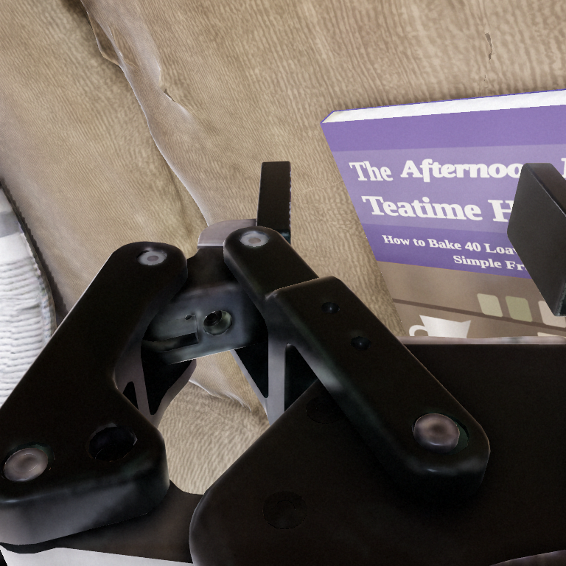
How much is the distance from point (47, 49) to point (505, 23)? In cm, please. Just the number.
31.3
From the camera, how far is point (354, 459)? In cm, please. Just the number.
8.0
I'm trying to figure out if point (522, 554) or point (47, 49) is closer to the camera. Which?
point (522, 554)
Point (122, 295) vs point (33, 286), which is nearer the lens?
point (122, 295)
Depth to point (109, 453), please. In cm, please. Just the number.
8.1
